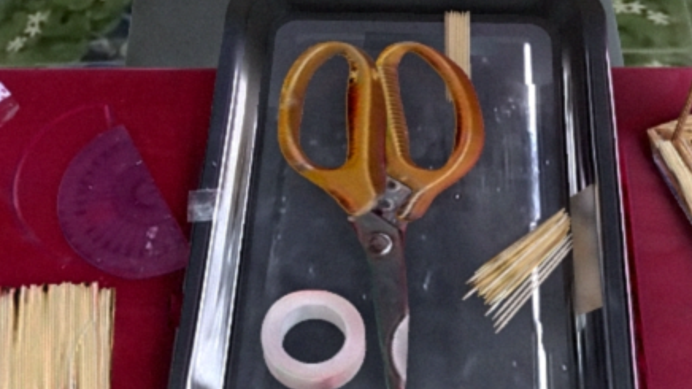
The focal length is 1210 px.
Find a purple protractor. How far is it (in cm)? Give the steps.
Position in the image: (142, 231)
Endpoints: (67, 241), (160, 190)
Size in the image = sqrt((160 - 67)^2 + (241 - 190)^2) = 106 px
Actual size: about 5.6 cm
Distance from the camera = focal length * actual size / size in the image = 1210 * 5.6 / 106 = 63.9 cm
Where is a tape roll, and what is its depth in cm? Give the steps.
Position in the image: (292, 307)
Endpoints: (262, 341), (364, 341)
Size in the image = 364 - 262 = 102 px
Actual size: about 4.9 cm
Distance from the camera = focal length * actual size / size in the image = 1210 * 4.9 / 102 = 58.1 cm
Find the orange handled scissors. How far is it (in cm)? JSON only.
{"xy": [389, 143], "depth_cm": 64.3}
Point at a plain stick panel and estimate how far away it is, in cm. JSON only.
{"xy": [65, 353], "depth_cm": 59.7}
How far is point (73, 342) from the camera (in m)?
0.600
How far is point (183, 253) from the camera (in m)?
0.628
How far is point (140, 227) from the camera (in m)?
0.640
